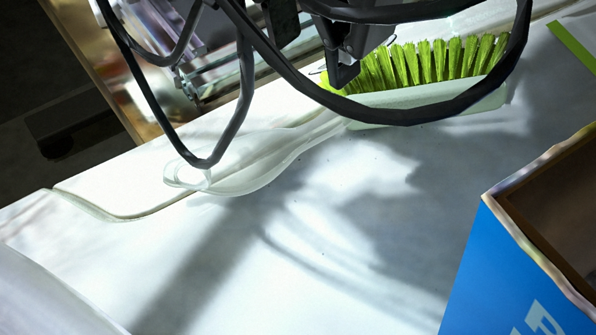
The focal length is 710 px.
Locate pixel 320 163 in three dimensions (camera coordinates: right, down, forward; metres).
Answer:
(0.016, -0.003, 0.499)

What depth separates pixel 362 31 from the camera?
0.357 m

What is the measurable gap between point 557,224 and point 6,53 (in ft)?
6.274

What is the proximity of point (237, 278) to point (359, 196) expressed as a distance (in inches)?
3.97

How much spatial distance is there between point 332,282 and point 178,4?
0.458m

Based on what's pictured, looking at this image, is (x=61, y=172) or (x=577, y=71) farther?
(x=61, y=172)

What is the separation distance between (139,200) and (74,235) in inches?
1.99

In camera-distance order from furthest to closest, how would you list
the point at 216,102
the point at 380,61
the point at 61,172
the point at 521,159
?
the point at 61,172 → the point at 216,102 → the point at 380,61 → the point at 521,159

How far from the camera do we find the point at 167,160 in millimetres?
555

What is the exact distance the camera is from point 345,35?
0.384 metres

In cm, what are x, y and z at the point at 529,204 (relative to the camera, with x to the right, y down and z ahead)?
(6.7, 1.1, 20.6)

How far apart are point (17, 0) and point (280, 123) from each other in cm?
174.6

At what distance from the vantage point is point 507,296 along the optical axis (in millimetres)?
198

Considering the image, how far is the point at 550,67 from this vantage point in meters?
0.554

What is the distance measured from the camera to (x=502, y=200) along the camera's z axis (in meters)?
0.188

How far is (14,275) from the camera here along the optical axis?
148mm

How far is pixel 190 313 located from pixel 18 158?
55.31 inches

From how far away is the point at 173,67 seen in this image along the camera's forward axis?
2.285 feet

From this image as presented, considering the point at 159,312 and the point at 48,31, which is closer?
the point at 159,312

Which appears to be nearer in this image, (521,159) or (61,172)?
(521,159)

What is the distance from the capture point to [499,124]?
0.518 metres

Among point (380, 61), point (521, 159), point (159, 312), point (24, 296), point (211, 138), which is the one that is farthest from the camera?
point (211, 138)

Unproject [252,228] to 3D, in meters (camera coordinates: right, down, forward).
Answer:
(-0.030, 0.040, 0.466)
